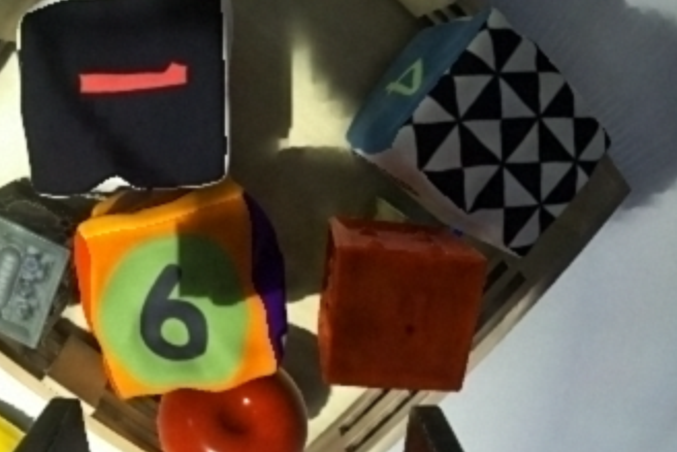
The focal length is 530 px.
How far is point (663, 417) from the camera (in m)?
0.357
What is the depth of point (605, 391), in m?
0.338
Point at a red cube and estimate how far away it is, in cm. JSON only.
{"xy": [417, 304], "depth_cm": 18.1}
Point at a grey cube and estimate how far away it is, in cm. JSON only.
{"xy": [31, 263], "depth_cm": 22.0}
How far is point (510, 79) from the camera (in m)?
0.178
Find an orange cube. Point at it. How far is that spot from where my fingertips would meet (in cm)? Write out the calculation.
Where the fingertips would meet: at (244, 415), depth: about 13.3 cm
Orange cube: at (223, 273), depth: about 19.8 cm
Forward = object depth - fingertip depth = 19.8 - 13.3 = 6.5 cm
Right of the fingertips: about -1.2 cm
Down from the fingertips: about -3.8 cm
Total distance = sqrt(forward^2 + right^2 + down^2) = sqrt(6.5^2 + (-1.2)^2 + (-3.8)^2) = 7.6 cm
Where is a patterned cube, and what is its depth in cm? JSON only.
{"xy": [444, 133], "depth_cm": 18.5}
